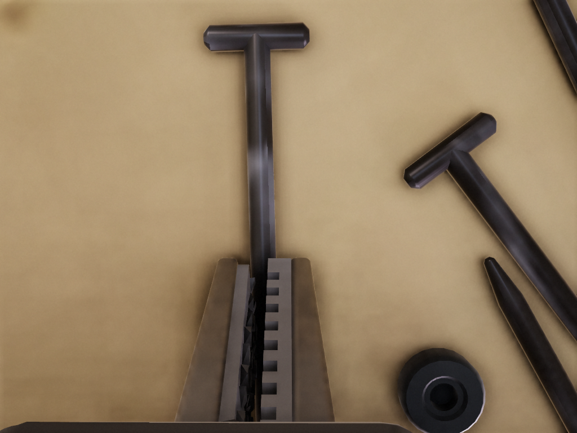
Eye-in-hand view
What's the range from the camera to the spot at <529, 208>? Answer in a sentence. The spot at <529, 208> sits 0.112 metres from the camera.
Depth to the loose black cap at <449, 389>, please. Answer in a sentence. The loose black cap at <449, 389> has a depth from the camera of 0.111 metres.
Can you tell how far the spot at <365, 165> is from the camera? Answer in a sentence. The estimated depth of the spot at <365, 165> from the camera is 0.113 metres.
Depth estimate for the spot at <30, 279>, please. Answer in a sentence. Judging by eye, the spot at <30, 279> is 0.116 metres from the camera.
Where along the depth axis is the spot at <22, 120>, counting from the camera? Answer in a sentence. The camera's distance to the spot at <22, 120> comes out to 0.115 metres.
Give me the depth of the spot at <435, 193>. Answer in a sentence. The depth of the spot at <435, 193> is 0.113 metres.
